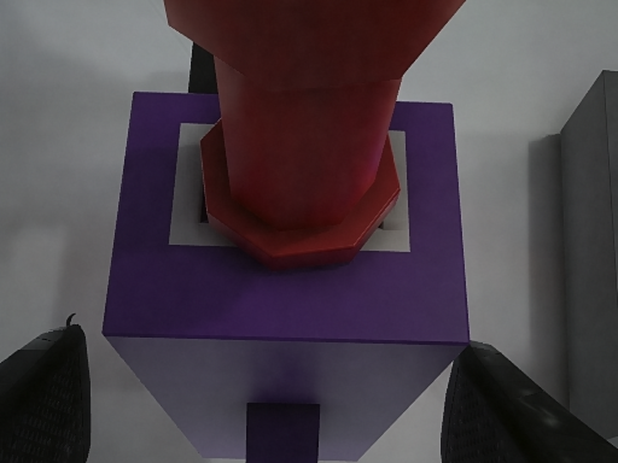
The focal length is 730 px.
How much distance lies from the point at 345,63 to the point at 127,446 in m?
0.24

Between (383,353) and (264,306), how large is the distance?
1.3cm

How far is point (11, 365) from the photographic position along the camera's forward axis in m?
0.10

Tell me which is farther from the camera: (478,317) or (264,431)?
(478,317)

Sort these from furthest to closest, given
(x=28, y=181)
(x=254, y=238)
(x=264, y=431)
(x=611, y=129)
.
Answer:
(x=28, y=181) → (x=611, y=129) → (x=264, y=431) → (x=254, y=238)

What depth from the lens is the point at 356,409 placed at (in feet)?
0.34

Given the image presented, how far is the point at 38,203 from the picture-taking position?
28.9 cm

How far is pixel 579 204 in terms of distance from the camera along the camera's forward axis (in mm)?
279

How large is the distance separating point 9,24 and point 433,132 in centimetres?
29.3

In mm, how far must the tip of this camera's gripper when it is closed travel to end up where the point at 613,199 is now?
173

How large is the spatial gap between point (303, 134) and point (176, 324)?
26 mm

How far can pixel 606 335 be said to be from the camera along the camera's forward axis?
0.24 m

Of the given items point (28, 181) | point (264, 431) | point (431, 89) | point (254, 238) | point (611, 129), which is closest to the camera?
point (254, 238)

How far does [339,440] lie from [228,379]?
54 millimetres

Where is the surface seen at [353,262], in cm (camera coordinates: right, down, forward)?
(0.4, 0.3, 7.3)

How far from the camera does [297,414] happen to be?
100 millimetres

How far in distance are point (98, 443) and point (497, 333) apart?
0.492 feet

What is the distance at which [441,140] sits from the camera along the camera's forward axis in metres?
0.08

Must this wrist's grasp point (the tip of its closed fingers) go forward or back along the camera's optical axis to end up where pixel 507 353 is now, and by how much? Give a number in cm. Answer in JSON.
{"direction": "forward", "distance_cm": 15.1}

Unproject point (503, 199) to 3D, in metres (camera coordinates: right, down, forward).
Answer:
(0.079, -0.013, 0.298)

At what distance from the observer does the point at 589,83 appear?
1.057 feet

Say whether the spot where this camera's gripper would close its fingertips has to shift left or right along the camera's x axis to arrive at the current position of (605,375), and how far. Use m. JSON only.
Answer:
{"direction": "right", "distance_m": 0.103}

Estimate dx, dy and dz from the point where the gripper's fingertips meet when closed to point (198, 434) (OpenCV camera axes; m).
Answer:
(-0.013, 0.011, 0.007)

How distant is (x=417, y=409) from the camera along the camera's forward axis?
26.4 cm

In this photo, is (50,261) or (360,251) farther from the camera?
(50,261)

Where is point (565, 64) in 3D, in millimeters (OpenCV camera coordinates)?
(114, -74, 326)

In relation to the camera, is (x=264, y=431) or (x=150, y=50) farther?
(x=150, y=50)
